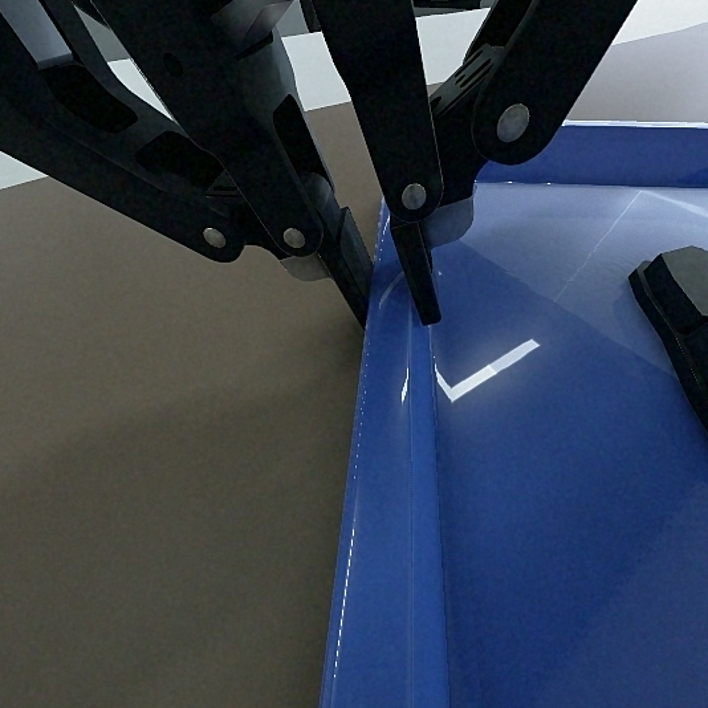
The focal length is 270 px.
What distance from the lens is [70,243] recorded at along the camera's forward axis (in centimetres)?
20.3

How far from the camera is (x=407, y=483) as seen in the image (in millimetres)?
51

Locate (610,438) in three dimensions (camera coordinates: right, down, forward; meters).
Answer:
(0.081, 0.026, 0.079)

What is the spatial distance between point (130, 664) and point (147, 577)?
0.68 inches

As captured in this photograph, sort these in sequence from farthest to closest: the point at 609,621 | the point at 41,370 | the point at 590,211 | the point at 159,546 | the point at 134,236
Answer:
the point at 134,236 → the point at 590,211 → the point at 41,370 → the point at 159,546 → the point at 609,621

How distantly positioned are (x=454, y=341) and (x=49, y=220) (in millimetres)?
308

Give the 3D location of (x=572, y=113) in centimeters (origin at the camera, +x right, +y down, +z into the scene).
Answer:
(24.2, -26.4, 28.2)

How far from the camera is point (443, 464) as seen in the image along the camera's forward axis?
7.9cm

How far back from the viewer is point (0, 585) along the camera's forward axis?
0.087m

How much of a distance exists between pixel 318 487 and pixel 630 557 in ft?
0.279

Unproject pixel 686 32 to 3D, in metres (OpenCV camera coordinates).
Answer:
(0.650, -0.625, 0.480)

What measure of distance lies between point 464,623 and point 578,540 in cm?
3.6

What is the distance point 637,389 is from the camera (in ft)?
0.288

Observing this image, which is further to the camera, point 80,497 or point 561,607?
point 80,497

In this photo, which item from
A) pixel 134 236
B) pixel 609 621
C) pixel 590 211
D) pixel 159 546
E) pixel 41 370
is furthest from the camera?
pixel 134 236

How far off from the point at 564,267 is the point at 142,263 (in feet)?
0.784

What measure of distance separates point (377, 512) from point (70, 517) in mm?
108

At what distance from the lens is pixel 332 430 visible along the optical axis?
4.00 inches

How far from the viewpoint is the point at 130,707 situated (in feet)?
0.225

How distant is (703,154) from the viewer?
0.517ft

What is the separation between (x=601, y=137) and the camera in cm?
16.2

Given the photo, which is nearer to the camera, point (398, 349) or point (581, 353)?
point (398, 349)
